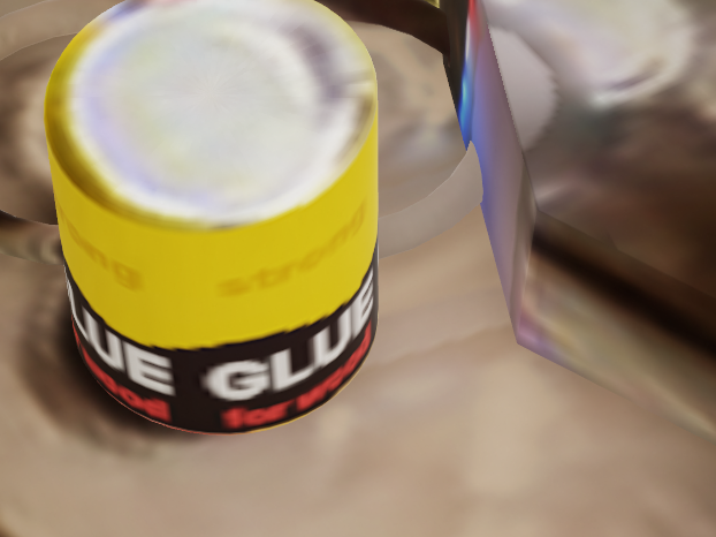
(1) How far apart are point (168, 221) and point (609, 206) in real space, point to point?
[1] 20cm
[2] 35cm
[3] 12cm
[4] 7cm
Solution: 3
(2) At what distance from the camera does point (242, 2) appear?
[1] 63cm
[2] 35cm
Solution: 1
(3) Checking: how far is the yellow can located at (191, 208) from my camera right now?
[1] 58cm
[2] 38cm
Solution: 1
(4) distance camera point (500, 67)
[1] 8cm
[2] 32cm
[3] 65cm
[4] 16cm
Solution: 3
